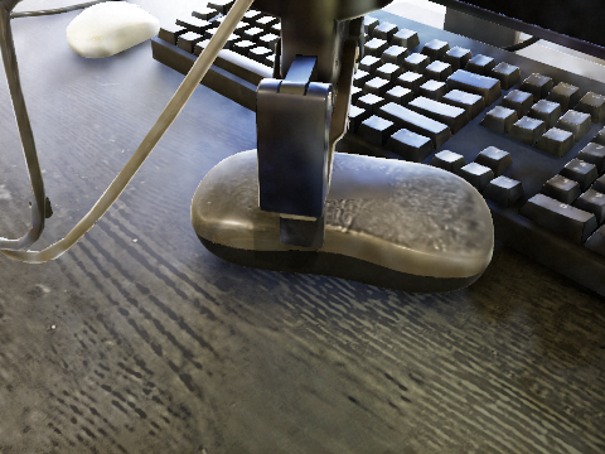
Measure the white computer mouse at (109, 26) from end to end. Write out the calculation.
Actual span ≈ 8.6 cm
Endpoints: (68, 45), (147, 11)
Span in pixels = √((147 − 68)² + (45 − 11)²) = 86 px
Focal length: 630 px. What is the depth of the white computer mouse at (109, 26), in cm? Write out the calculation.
Depth = focal length × actual span ÷ span in pixels = 630 × 8.6 ÷ 86 = 63.0 cm
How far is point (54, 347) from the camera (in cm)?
34.4
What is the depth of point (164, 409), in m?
0.31
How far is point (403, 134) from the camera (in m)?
0.42
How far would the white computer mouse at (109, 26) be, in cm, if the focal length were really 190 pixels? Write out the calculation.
Depth = focal length × actual span ÷ span in pixels = 190 × 8.6 ÷ 86 = 19.0 cm
